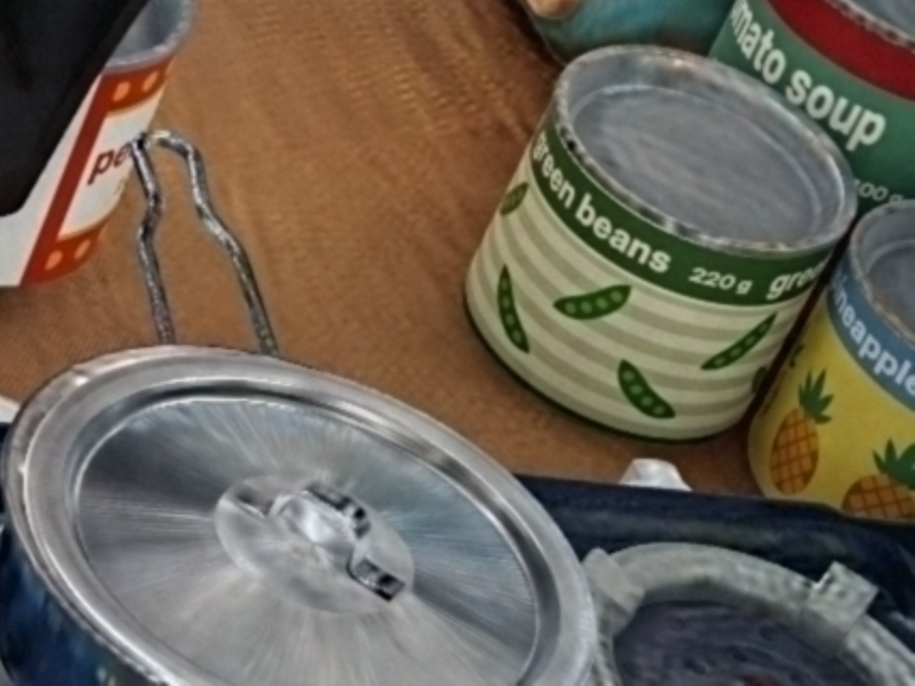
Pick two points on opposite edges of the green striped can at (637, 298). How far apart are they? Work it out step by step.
Real size ≈ 6.6 cm
Opposite edges: (491, 225), (770, 366)
Size in the image = √((770 − 491)² + (366 − 225)²) = 313 px
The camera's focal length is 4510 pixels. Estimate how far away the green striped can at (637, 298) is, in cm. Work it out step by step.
Depth = focal length × real size / size in the image = 4510 × 6.6 / 313 = 95.1 cm
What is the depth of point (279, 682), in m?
0.72
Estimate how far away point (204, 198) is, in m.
0.83
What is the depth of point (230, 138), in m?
1.00
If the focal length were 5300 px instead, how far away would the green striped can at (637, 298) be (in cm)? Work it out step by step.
Depth = focal length × real size / size in the image = 5300 × 6.6 / 313 = 111.8 cm
